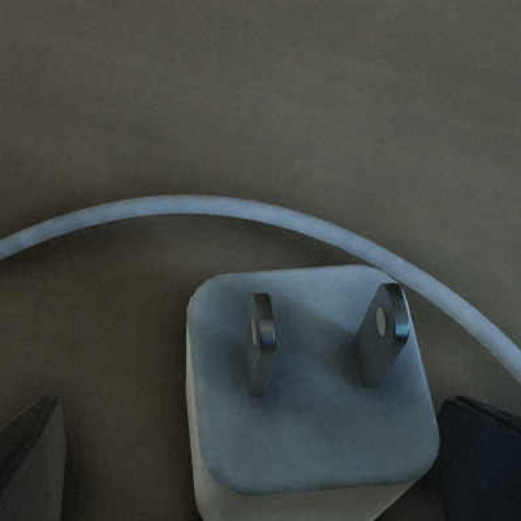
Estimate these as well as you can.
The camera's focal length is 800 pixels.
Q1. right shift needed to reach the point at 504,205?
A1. yes

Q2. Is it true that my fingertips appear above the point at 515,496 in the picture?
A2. yes

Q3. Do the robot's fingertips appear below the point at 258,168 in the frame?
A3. yes

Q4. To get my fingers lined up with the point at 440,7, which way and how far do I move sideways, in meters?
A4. 0.043 meters to the right

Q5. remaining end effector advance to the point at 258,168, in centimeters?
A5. ~4.7 centimeters

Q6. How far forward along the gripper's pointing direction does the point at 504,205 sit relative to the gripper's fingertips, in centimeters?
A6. ~3.8 centimeters

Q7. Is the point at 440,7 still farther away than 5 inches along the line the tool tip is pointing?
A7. no

